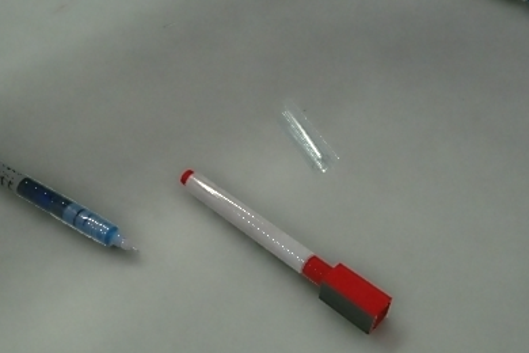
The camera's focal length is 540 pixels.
(1) Measure the straight-line distance from the red pen cap at x=358, y=308 to the blue pen at x=76, y=219. Round it.
Solution: ~0.12 m
(2) depth of the blue pen at x=76, y=219
Round it.
Solution: ~0.23 m
(3) What's the depth to the red pen cap at x=358, y=308? Round it.
Solution: ~0.19 m
(4) Can u tell how long the red pen cap at x=358, y=308 is
Round it.
Solution: ~0.04 m
(5) The white pen at x=209, y=194 is how far from the camera? Round it.
Solution: ~0.24 m
